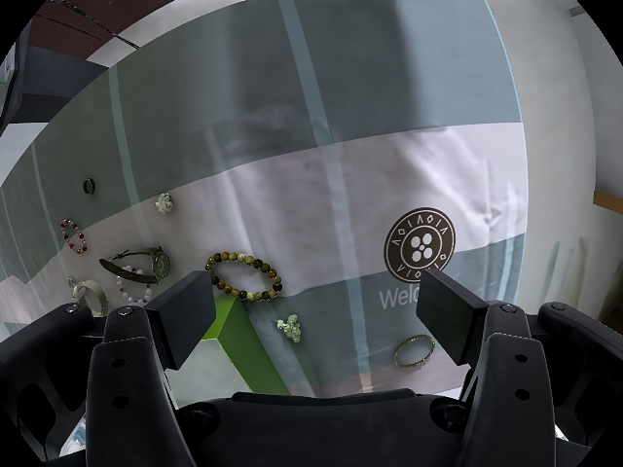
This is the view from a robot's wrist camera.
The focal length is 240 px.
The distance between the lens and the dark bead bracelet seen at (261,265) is 9.0 inches.
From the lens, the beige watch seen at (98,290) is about 9.4 inches away.
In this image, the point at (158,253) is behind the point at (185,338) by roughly 5.8 inches.
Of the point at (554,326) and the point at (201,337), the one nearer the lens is the point at (554,326).
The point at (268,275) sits 9.1 inches from the camera.
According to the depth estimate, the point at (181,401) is 12.4 inches from the camera.
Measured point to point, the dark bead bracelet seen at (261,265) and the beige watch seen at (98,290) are 9.8 inches apart.
